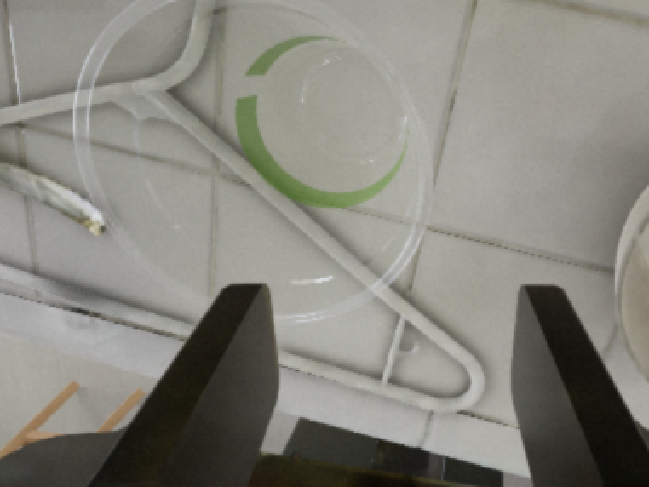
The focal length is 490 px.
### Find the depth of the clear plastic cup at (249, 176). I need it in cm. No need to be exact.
20

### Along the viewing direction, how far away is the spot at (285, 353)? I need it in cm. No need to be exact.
30

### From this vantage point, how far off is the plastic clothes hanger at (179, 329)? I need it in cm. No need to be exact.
31

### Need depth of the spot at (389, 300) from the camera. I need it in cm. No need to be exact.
26

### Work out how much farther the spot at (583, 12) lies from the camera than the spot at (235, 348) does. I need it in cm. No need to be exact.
12

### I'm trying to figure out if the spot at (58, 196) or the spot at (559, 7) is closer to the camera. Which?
spot at (559, 7)

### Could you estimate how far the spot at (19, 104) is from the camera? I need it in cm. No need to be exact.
28

